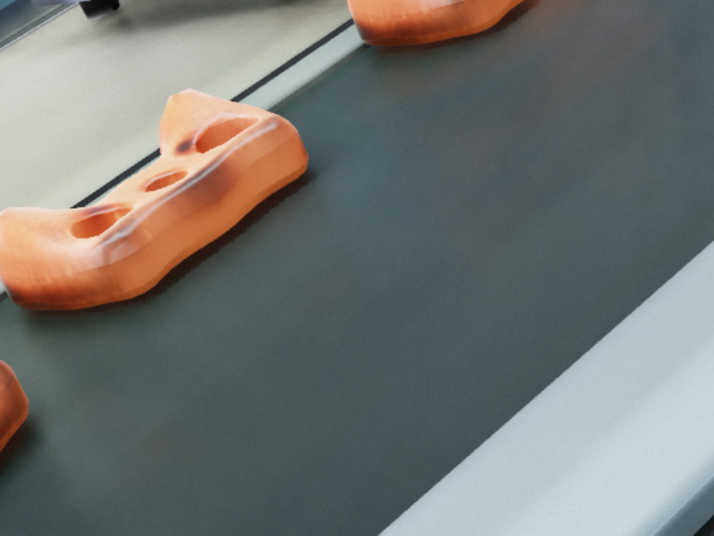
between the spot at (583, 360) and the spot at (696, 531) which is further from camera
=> The spot at (583, 360)
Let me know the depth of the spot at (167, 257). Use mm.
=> About 876 mm
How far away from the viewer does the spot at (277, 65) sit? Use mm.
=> About 1108 mm
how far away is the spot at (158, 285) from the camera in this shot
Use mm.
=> About 875 mm
